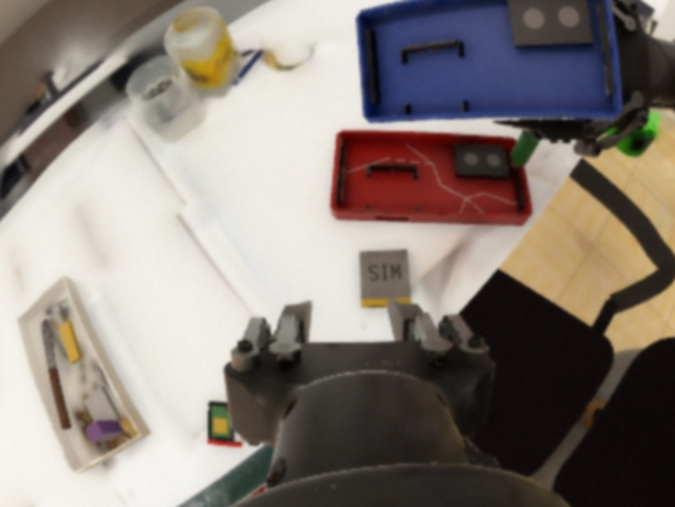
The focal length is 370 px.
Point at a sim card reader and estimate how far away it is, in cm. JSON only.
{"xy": [378, 266], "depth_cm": 28.2}
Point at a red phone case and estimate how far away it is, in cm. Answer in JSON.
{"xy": [366, 191], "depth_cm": 31.8}
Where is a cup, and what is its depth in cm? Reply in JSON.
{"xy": [150, 98], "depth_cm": 35.8}
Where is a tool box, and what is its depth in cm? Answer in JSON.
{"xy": [88, 378], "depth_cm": 26.7}
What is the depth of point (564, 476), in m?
0.407
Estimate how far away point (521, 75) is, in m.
0.194
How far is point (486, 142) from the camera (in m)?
0.318
